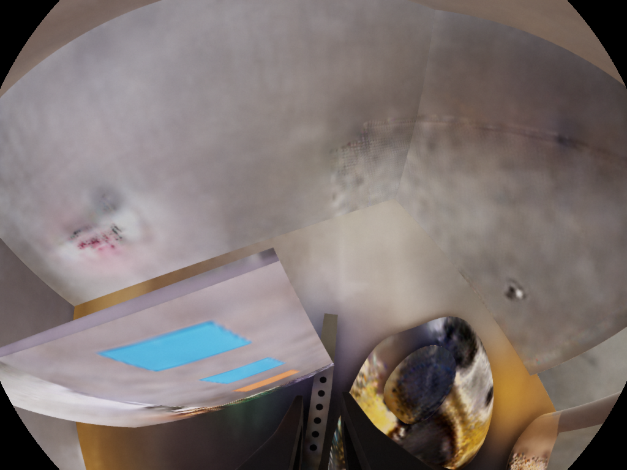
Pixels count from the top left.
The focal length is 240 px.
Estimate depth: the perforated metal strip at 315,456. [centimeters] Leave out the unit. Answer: 8.0
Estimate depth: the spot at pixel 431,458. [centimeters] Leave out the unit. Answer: 7.1
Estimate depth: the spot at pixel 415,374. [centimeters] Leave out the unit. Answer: 9.9
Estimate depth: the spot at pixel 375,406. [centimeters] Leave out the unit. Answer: 9.3
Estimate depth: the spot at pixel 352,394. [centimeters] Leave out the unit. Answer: 10.1
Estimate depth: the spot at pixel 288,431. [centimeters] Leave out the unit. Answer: 6.4
